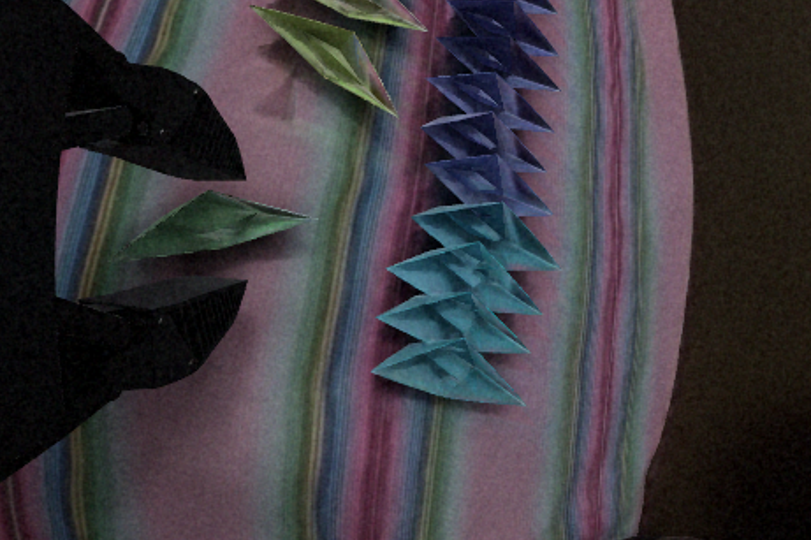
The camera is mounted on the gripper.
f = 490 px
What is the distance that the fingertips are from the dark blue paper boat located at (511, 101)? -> 17.8 cm
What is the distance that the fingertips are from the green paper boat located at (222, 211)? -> 2.0 cm
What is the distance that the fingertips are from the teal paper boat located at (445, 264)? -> 11.3 cm
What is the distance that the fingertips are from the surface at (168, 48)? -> 9.4 cm
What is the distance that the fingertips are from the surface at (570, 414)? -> 23.7 cm
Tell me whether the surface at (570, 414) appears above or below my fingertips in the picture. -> below
